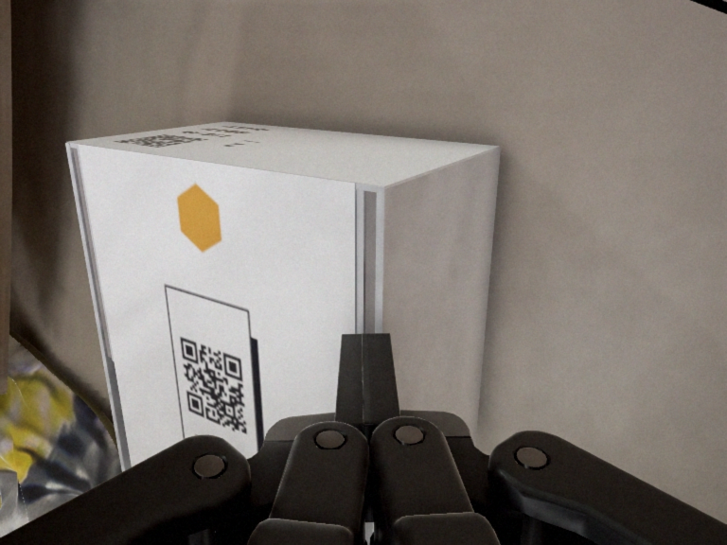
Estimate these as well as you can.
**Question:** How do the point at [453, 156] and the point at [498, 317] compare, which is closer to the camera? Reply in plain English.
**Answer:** Going with the point at [453, 156].

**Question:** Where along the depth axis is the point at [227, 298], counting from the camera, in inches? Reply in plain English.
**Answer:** Depth: 6.9 inches.

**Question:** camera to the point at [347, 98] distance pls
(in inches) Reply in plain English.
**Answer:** The depth is 8.6 inches.

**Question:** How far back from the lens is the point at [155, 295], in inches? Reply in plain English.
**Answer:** I'd say 7.6 inches.

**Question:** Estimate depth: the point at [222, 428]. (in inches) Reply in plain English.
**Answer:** That's 7.7 inches.

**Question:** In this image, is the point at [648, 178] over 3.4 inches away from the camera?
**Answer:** Yes

